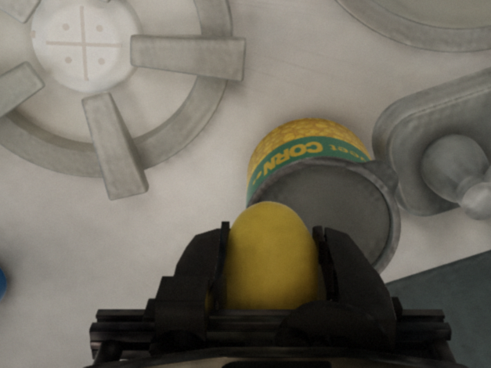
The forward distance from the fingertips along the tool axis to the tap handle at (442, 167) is five centimetres.
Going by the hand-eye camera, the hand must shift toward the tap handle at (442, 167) up.
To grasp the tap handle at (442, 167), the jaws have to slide right.
